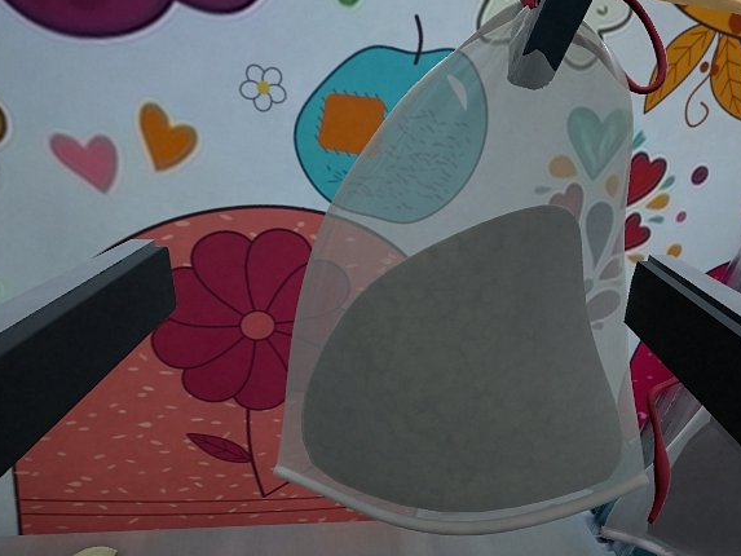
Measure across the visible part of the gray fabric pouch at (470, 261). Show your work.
Physical span ≈ 12.8 cm
Endpoints: (459, 535), (481, 25)
Span in the image = √((481 − 459)² + (535 − 25)²) = 510 px
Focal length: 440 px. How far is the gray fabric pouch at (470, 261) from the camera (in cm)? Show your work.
Distance = focal length × physical span / span in the image = 440 × 12.8 / 510 = 11.0 cm
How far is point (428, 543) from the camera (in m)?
0.434
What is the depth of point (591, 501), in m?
0.117
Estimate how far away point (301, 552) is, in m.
0.399
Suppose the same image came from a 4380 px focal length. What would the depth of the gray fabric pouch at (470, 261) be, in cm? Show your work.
Distance = focal length × physical span / span in the image = 4380 × 12.8 / 510 = 109.9 cm
